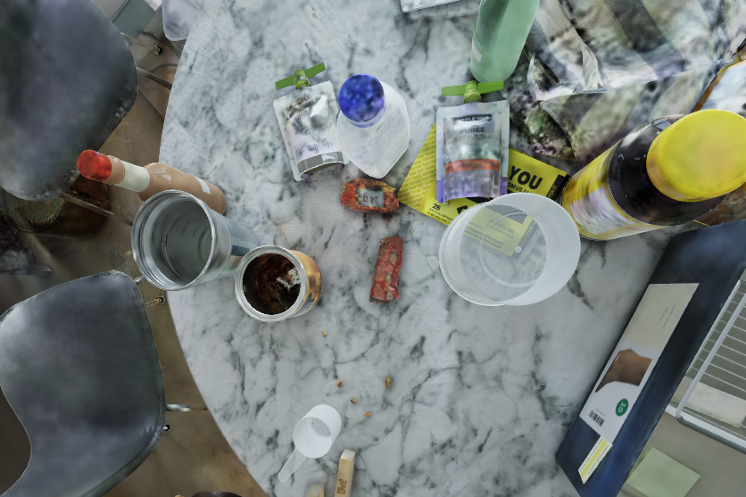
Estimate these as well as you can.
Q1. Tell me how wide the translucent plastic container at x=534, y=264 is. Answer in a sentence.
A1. To fit around the translucent plastic container at x=534, y=264, the fingers should spread 8.4 cm.

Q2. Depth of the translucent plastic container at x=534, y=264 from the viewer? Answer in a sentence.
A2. In this image, the depth of the translucent plastic container at x=534, y=264 is roughly 28.1 cm.

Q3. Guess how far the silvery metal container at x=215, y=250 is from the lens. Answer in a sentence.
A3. Looking through the camera, the silvery metal container at x=215, y=250 is about 36.0 cm away.

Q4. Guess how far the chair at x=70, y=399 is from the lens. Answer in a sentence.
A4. The chair at x=70, y=399 has a depth from the camera of 93.2 cm.

